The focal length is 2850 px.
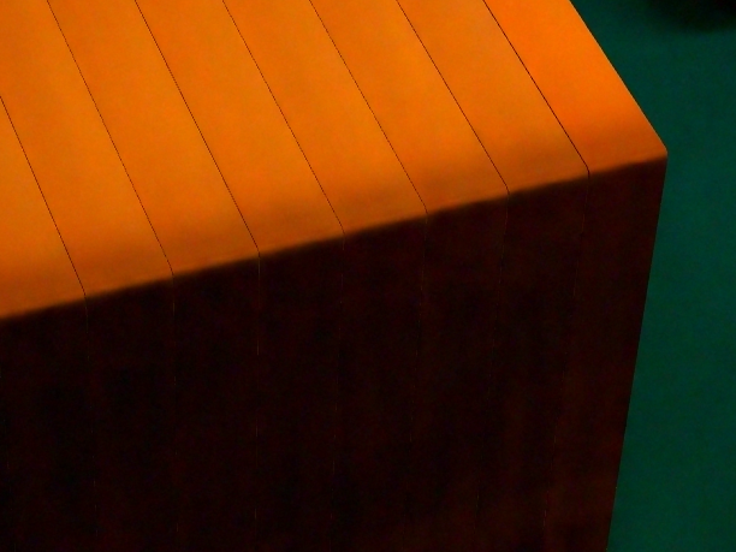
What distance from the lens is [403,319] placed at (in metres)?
0.359

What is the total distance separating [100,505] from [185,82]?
5.5 cm

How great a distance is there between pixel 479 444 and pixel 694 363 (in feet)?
0.337

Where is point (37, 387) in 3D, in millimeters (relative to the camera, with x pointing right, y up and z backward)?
(-40, -13, -343)

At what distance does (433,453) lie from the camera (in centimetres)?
38.1

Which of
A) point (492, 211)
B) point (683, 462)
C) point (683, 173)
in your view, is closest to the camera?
point (492, 211)

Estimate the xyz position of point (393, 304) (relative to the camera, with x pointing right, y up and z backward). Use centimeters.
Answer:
(0.3, -0.4, -35.7)

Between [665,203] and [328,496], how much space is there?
14.4 cm

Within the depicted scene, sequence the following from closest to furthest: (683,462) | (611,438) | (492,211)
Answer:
(492,211), (611,438), (683,462)

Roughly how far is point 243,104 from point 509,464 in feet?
0.217

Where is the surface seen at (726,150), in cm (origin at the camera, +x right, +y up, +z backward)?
(6.5, 2.3, -51.4)

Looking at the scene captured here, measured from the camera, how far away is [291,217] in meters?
0.345

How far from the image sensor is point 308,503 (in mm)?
379

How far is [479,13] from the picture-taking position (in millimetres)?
373

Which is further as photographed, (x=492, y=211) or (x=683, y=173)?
(x=683, y=173)

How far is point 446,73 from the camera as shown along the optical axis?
364 millimetres

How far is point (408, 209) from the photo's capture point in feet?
1.138

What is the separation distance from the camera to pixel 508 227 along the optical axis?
35.4 centimetres

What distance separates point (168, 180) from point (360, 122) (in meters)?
0.026

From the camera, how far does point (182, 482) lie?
366 mm

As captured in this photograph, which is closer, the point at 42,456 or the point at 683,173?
the point at 42,456

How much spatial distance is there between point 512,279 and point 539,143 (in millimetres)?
18

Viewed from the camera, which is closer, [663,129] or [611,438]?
[611,438]
